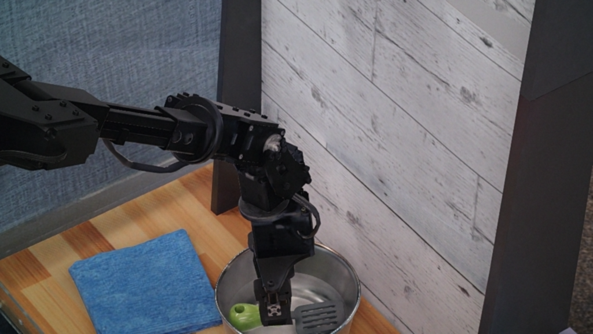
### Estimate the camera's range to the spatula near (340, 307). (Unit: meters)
1.63

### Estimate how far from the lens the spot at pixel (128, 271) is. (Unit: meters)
1.67

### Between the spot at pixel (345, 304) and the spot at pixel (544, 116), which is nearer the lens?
spot at pixel (544, 116)

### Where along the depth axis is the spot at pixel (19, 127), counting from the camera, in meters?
1.25

